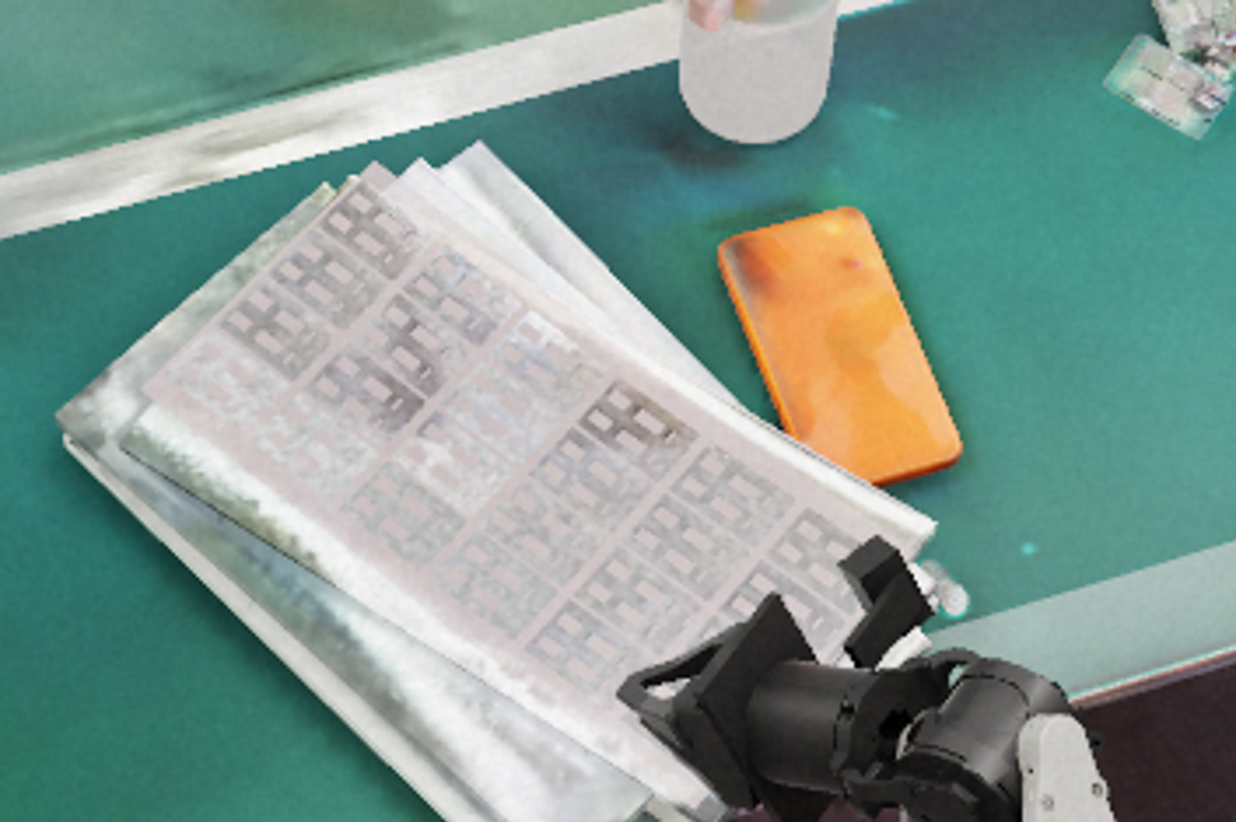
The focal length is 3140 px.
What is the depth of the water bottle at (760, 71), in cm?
175.8
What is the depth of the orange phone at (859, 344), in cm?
177.4
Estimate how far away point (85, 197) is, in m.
1.74
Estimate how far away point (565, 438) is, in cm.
163.1
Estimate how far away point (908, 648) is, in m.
1.65
